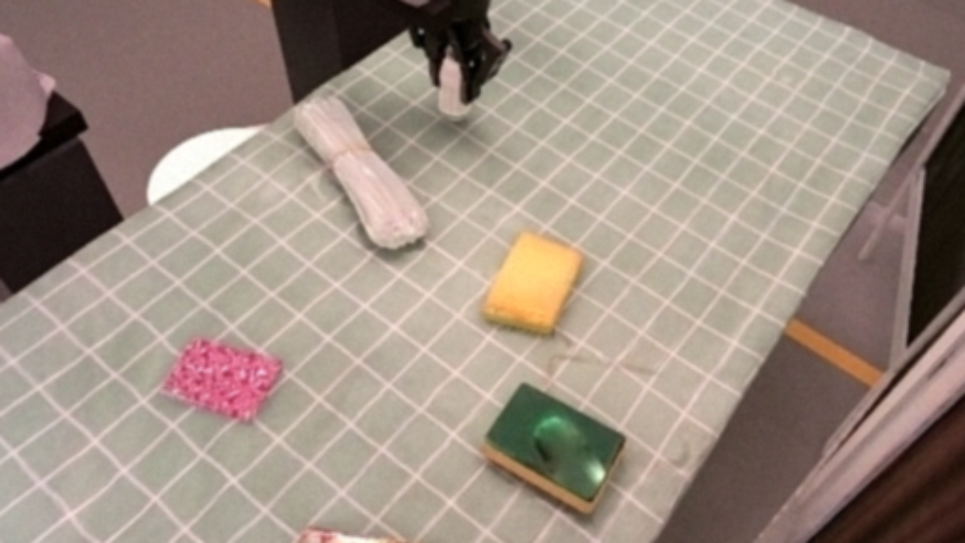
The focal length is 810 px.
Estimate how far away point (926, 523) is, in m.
0.514
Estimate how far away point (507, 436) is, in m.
0.676
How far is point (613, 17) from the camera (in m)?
1.092
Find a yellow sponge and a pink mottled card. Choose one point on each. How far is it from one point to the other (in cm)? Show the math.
Yellow sponge: at (509, 302), depth ≈ 77.1 cm
Pink mottled card: at (206, 383), depth ≈ 71.1 cm
Offset in the image plane ≈ 26.9 cm
Depth offset = 77.1 − 71.1 = 6.0 cm
Total distance = √(offset in the image plane² + depth offset²) = √(26.9² + 6.0²) = 27.6 cm
